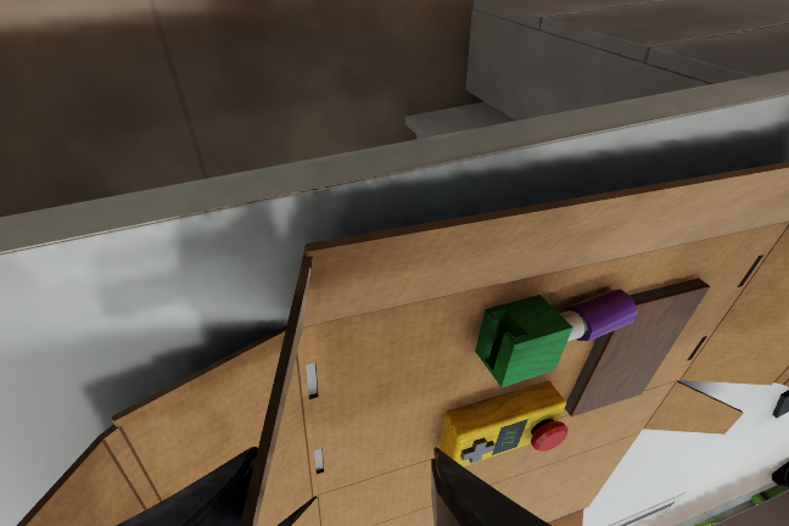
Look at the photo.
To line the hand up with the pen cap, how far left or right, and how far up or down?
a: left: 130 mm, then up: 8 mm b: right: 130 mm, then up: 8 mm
b
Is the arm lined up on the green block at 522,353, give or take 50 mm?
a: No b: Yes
a
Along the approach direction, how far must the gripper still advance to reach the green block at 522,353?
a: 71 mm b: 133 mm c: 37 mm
a
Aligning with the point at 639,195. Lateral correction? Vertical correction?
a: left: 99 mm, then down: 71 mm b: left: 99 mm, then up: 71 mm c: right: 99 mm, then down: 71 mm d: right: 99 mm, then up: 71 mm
d
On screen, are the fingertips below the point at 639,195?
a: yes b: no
a
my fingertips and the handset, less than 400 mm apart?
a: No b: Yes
b
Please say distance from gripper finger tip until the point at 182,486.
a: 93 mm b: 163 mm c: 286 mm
a
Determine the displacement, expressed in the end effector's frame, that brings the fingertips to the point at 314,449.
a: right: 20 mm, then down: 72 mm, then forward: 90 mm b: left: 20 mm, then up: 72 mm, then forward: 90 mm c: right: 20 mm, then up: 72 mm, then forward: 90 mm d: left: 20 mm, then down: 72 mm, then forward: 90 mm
d
